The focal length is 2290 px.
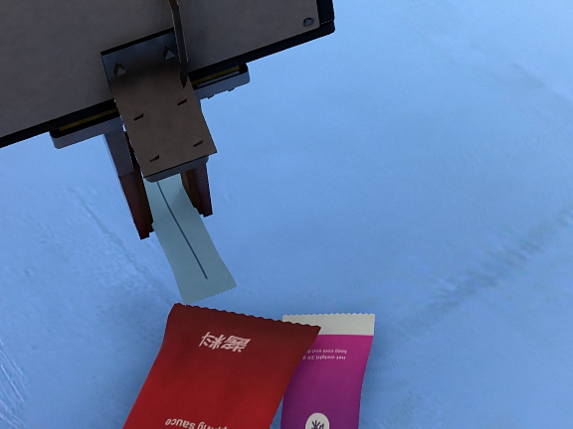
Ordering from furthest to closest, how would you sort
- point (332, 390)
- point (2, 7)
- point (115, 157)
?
point (332, 390) > point (115, 157) > point (2, 7)

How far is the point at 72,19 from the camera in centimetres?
77.0

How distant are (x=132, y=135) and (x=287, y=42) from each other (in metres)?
0.067

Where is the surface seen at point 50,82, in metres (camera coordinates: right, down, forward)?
(-0.081, -0.045, 0.789)

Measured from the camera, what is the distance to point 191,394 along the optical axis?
902 mm

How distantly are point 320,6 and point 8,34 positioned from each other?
0.375 ft

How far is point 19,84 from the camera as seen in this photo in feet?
2.575

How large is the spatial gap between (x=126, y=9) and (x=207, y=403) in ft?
0.621

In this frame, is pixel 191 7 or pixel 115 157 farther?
pixel 115 157

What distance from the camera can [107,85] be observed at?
0.801 m

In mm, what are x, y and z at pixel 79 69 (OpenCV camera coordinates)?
(-71, -50, 789)

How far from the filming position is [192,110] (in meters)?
0.798

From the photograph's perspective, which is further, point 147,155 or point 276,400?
point 276,400

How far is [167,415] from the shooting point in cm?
89.9

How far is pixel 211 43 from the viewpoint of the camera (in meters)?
0.803

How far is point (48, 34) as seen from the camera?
77.2cm

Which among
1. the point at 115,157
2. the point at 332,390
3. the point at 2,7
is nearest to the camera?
the point at 2,7

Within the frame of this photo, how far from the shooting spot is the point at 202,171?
875 millimetres

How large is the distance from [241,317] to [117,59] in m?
0.174

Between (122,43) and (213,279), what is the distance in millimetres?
114

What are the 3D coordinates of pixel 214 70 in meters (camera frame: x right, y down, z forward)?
(-0.026, -0.051, 0.814)
